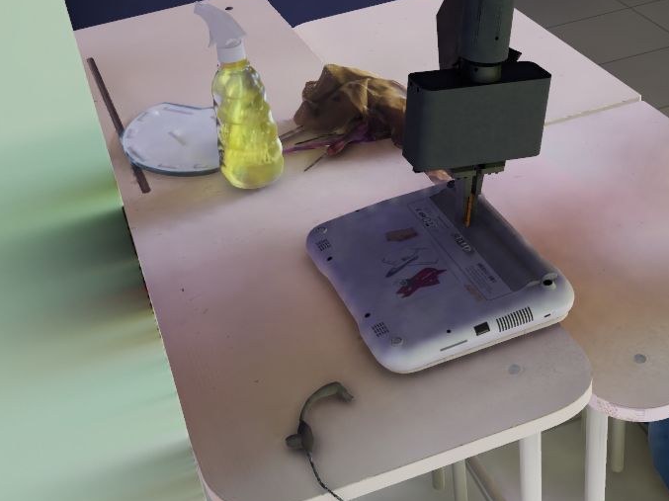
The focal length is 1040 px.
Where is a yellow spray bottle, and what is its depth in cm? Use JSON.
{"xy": [236, 125], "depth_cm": 124.6}
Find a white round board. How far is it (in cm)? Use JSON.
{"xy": [154, 142], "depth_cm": 141.4}
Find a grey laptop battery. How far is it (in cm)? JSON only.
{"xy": [496, 232], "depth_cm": 109.3}
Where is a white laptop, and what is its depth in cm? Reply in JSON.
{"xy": [401, 262], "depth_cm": 108.1}
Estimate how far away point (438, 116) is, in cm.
96.6
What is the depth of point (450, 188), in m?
1.175
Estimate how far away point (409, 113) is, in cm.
98.7
